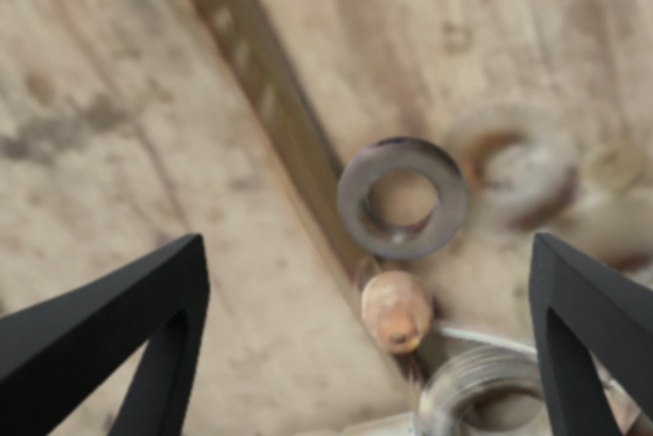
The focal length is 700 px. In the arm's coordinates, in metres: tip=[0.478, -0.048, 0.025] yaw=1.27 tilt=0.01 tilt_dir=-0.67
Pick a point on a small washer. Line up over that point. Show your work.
Small washer: at (349, 195)
Going straight down, the gripper lands at: (372, 183)
Error right in the image ≈ -0.005 m
Error up in the image ≈ -0.003 m
Image right, in the arm's axes = (cos(yaw), sin(yaw)) = (cos(1.27), sin(1.27)) = (0.296, 0.955)
Image up, in the arm's axes = (-sin(yaw), cos(yaw)) = (-0.955, 0.296)
Move = error right × image right + error up × image up = -0.005 × (0.296, 0.955) + (-0.003) × (-0.955, 0.296) = (0.001, -0.006) m
Target = tip + move = (0.478, -0.048) + (0.001, -0.006) = (0.479, -0.054) m
Distance to move = √(0.001² + (-0.006)²) = 0.006 m
Lined up to begin with (within 0.02 m)? 0.006 < 0.02, so yes
